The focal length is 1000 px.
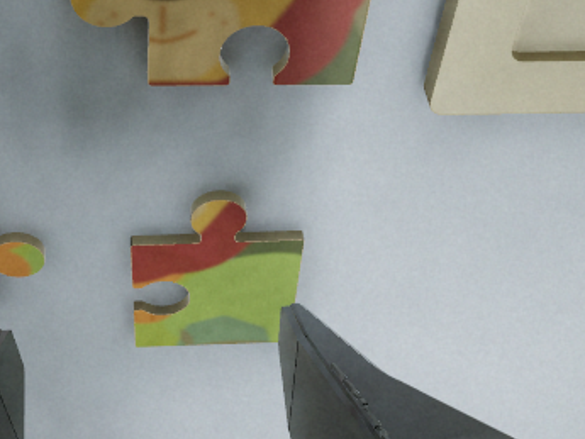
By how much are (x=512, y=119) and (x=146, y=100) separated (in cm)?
5.7

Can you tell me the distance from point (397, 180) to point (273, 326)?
0.130 feet

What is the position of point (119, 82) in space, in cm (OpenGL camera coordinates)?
(-2.5, 2.0, -14.6)

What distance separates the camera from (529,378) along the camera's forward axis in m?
0.219

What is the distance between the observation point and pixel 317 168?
0.164m

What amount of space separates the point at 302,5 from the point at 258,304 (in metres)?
0.065

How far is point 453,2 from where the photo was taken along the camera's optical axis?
0.457ft

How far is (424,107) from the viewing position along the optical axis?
15.8 cm

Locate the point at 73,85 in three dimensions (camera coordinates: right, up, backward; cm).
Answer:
(-3.2, 2.0, -14.5)

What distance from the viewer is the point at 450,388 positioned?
0.218m

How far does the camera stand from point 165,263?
0.173 metres

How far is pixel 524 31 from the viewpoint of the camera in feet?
0.478

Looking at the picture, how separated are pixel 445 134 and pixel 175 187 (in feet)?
0.143

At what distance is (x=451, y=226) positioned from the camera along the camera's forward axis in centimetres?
17.9

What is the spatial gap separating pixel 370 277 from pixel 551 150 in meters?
0.039

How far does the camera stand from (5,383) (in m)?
0.134

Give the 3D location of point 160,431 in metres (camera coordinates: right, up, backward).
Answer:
(-0.029, -0.047, -0.218)
